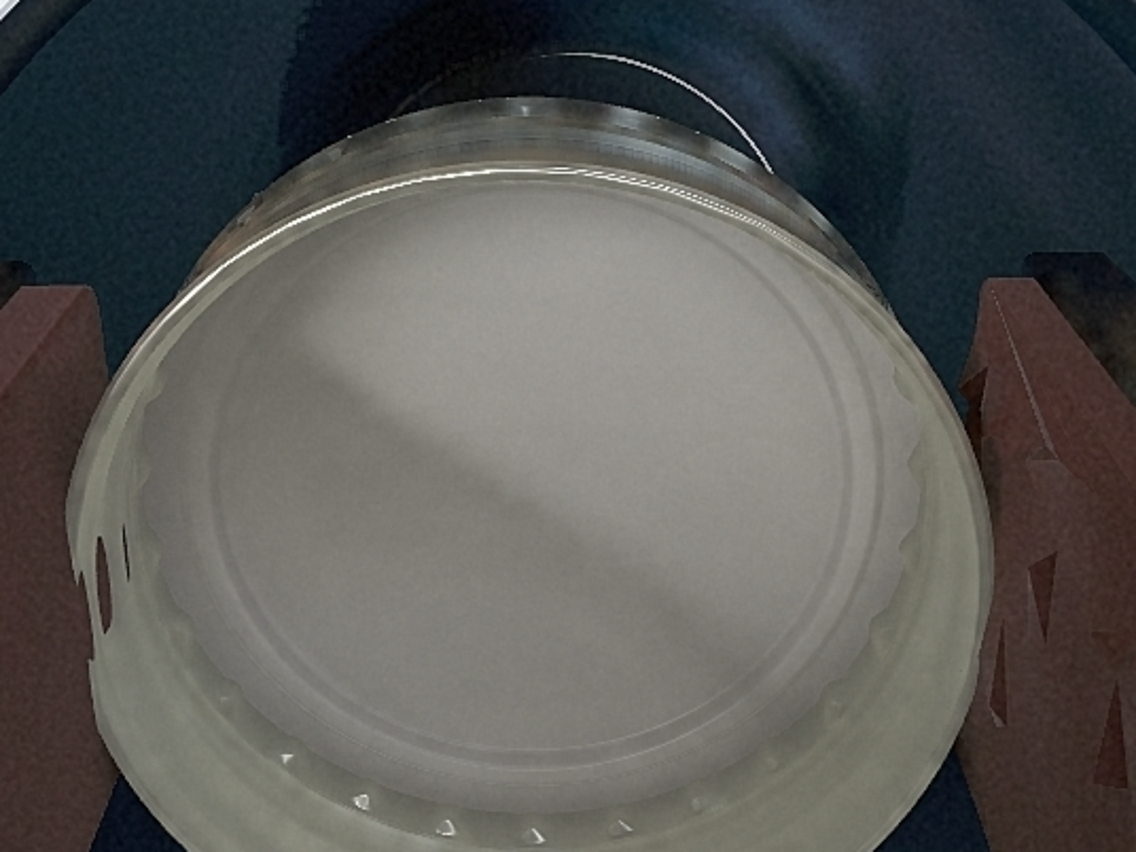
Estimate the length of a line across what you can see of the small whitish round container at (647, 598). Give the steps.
Physical size: about 3.9 cm
Opposite edges: (180, 289), (896, 825)
Size in the image = sqrt((896 - 180)^2 + (825 - 289)^2) = 894 px
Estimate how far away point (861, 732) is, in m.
0.08
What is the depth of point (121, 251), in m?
0.12
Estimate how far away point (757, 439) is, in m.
0.08
